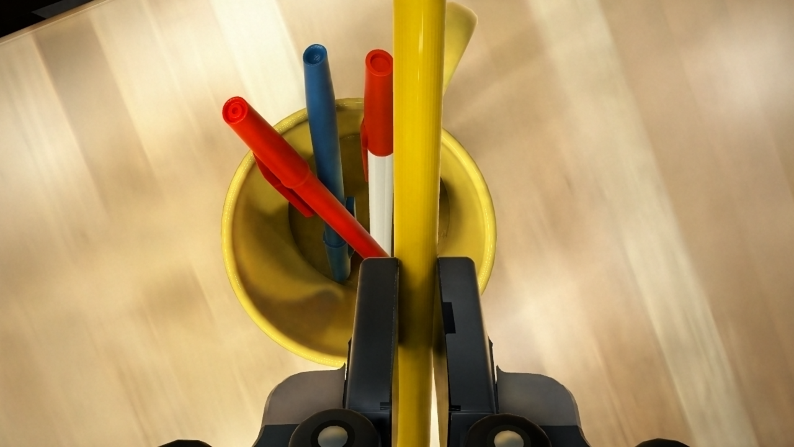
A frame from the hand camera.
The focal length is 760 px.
[request] Robot, how far forward along the tool axis is the red pen at x=335, y=211 from your fingertips? Measure in inches.
[reply] 4.1 inches.
[request] Gripper needs to go left or right to reach the blue pen at x=316, y=60?
[reply] Left.
[request] The red pen at x=335, y=211 right of the gripper?
[reply] No.
